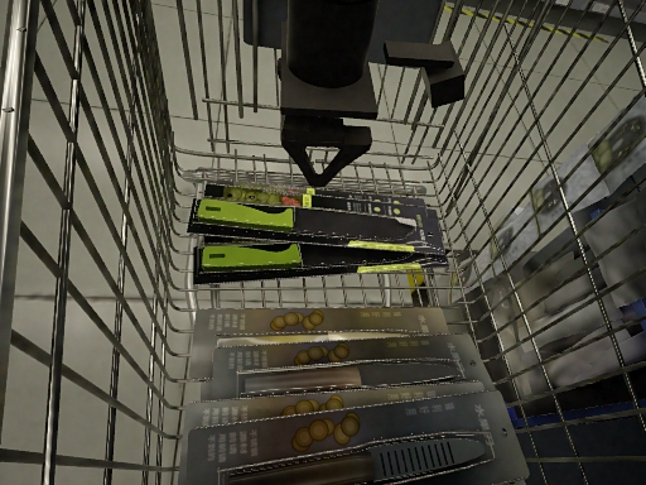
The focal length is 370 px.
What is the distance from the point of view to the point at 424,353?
40.6 centimetres

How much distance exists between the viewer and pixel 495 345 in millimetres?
798

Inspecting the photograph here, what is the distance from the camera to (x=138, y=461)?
683 mm

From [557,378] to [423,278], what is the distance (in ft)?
1.401

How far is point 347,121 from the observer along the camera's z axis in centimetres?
129.7

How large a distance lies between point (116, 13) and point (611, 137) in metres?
0.632

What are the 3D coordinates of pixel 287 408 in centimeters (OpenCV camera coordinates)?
(-3.2, 14.9, 32.9)

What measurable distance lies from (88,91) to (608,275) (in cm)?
137.3

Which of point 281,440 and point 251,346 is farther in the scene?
point 251,346

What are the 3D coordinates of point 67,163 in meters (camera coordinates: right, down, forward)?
(-0.111, -0.034, 0.159)

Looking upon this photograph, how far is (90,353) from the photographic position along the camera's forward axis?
2.488 feet

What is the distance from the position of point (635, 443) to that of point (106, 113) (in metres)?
0.684

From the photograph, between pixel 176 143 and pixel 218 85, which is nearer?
pixel 176 143

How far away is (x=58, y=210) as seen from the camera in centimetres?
90.4

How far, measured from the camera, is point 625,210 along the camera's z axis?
0.502m

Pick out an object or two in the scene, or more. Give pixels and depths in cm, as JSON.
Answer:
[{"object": "grey knife packet", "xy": [312, 371], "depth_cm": 35.4}, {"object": "black knife packet", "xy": [353, 215], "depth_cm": 48.6}]

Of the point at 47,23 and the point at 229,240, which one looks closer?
the point at 229,240

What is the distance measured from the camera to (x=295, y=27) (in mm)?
227
